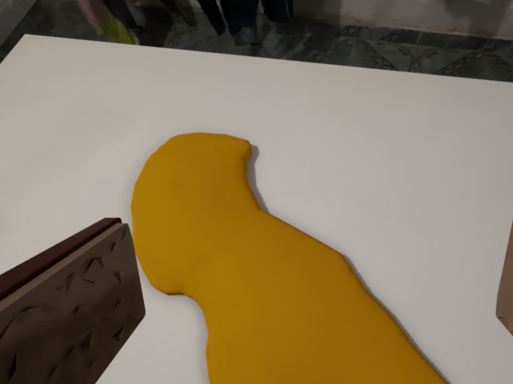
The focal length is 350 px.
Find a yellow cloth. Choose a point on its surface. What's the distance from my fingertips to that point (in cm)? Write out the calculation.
Where the fingertips would meet: pixel (314, 269), depth ≈ 7.4 cm
Yellow cloth: pixel (285, 360), depth ≈ 28.3 cm
Ahead = object depth - fingertip depth = 28.3 - 7.4 = 20.9 cm
Right of the fingertips ≈ -0.8 cm
Down from the fingertips ≈ 10.3 cm
Distance = √(ahead² + right² + down²) = √(20.9² + (-0.8)² + 10.3²) = 23.3 cm
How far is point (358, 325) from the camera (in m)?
0.295
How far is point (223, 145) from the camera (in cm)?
39.2
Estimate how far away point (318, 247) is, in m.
0.333
